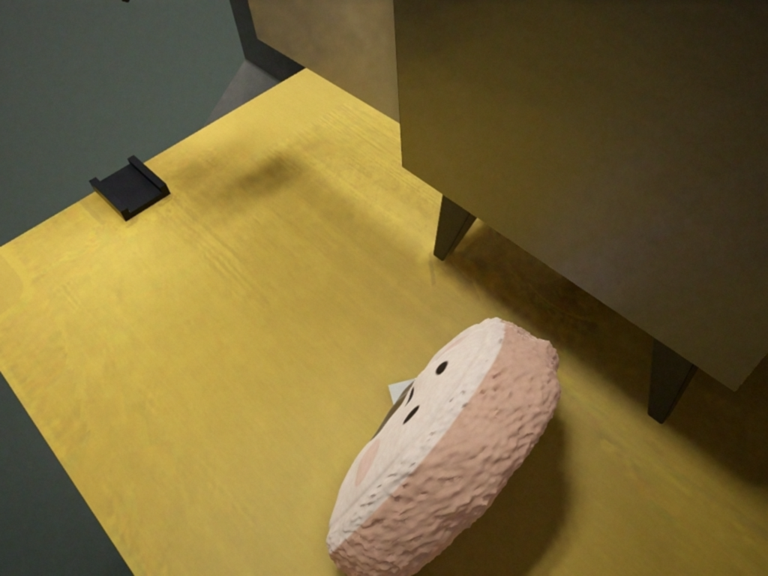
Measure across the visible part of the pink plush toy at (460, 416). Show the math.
True size ≈ 21.2 cm
Edges: (344, 572), (525, 330)
Apparent size = √((525 - 344)² + (572 - 330)²) = 302 px
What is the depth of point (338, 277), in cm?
64.0
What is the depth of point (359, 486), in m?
0.43
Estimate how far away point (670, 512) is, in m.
0.48
